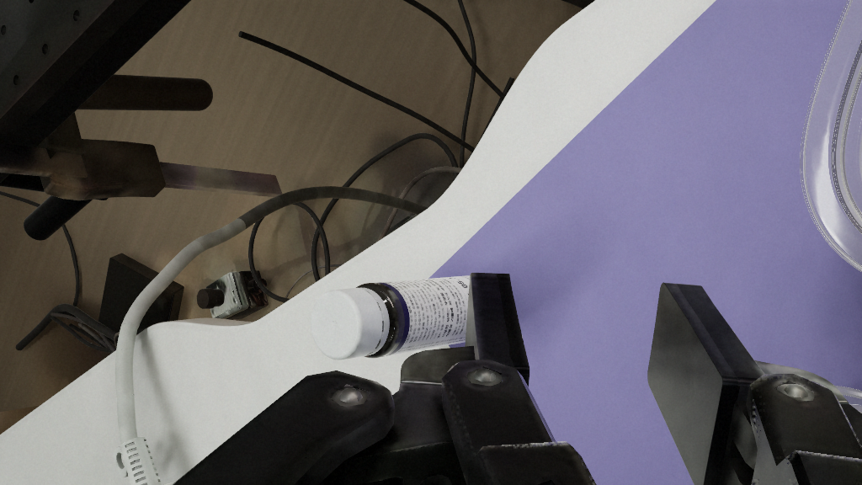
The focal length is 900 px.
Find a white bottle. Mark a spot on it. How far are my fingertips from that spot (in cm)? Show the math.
Where the fingertips would meet: pixel (579, 325), depth ≈ 17.1 cm
White bottle: pixel (407, 314), depth ≈ 28.1 cm
Forward = object depth − fingertip depth = 28.1 − 17.1 = 11.0 cm
Right of the fingertips ≈ -3.6 cm
Down from the fingertips ≈ 0.7 cm
Distance = √(forward² + right² + down²) = √(11.0² + (-3.6)² + 0.7²) = 11.6 cm
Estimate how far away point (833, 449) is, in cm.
11.1
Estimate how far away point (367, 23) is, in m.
1.342
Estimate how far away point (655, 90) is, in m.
0.290
